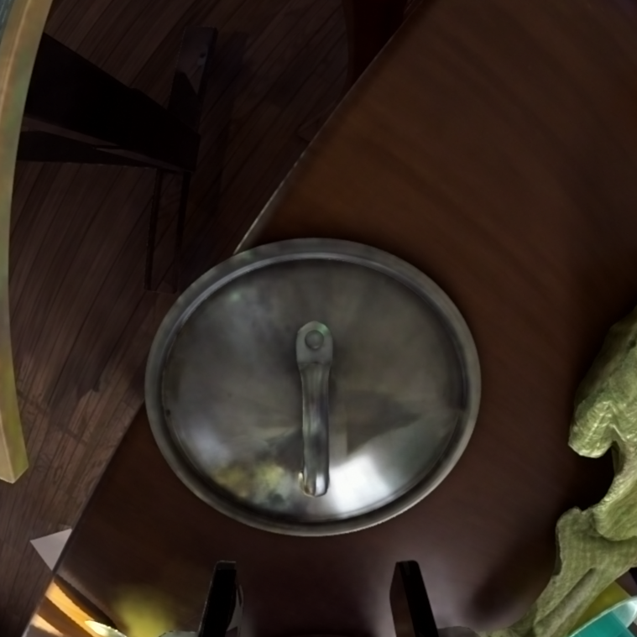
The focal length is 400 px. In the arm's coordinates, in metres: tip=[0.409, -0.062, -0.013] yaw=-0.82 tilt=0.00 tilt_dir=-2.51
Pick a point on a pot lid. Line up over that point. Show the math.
Pot lid: pixel (362, 384)
Where the gripper would land: (313, 465)
Gap right in the image ≈ 0.026 m
Gap up in the image ≈ 0.019 m
Image right, in the arm's axes = (cos(yaw), sin(yaw)) = (cos(-0.82), sin(-0.82)) = (0.682, -0.731)
Image up, in the arm's axes = (-sin(yaw), cos(yaw)) = (0.731, 0.682)
Move = gap right × image right + gap up × image up = 0.026 × (0.682, -0.731) + 0.019 × (0.731, 0.682) = (0.032, -0.006) m
Goal = tip + move = (0.409, -0.062) + (0.032, -0.006) = (0.441, -0.068) m
Length of the move = √(0.032² + (-0.006)²) = 0.033 m
Already lined up (within 0.02 m)? 0.033 ≥ 0.02, so no
